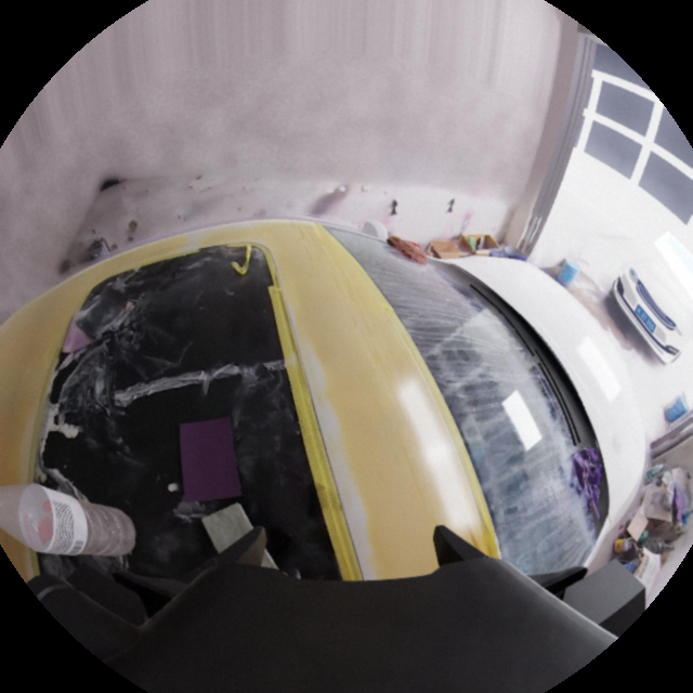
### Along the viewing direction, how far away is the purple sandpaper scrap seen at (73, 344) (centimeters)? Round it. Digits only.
37

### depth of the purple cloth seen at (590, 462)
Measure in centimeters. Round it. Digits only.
65

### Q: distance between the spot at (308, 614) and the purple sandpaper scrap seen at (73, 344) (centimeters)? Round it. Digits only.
66

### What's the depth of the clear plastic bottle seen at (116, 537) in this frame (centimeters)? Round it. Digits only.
17

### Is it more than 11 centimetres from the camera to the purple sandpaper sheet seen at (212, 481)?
Yes.

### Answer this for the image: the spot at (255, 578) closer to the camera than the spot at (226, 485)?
Yes.

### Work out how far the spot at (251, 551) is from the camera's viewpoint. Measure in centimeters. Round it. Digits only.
9

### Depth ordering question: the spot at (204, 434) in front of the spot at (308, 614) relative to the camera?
No.

